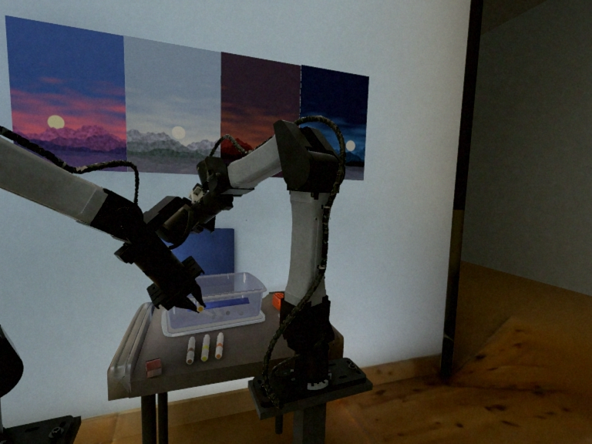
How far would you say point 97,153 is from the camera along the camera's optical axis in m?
0.872

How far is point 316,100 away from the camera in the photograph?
3.503ft

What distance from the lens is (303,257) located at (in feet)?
1.634

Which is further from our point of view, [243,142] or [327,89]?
[327,89]

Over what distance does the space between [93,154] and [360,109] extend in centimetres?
90.3

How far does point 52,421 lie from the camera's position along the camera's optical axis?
1.373ft

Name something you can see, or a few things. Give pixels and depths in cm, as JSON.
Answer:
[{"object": "box lid", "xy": [173, 332], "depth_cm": 71.6}]

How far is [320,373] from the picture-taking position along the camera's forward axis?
50.6 cm

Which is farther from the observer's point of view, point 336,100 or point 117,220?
point 336,100

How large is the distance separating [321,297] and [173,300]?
264 millimetres

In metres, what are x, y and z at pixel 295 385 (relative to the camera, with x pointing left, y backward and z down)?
(0.001, -0.511, 0.281)

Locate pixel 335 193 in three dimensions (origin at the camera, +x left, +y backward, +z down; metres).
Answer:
(-0.064, -0.478, -0.046)

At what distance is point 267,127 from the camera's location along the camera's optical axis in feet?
3.352

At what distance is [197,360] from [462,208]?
1.188 m

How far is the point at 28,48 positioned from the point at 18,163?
701 mm

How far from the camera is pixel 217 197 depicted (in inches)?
27.38

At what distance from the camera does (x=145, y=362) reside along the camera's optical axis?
0.611 metres
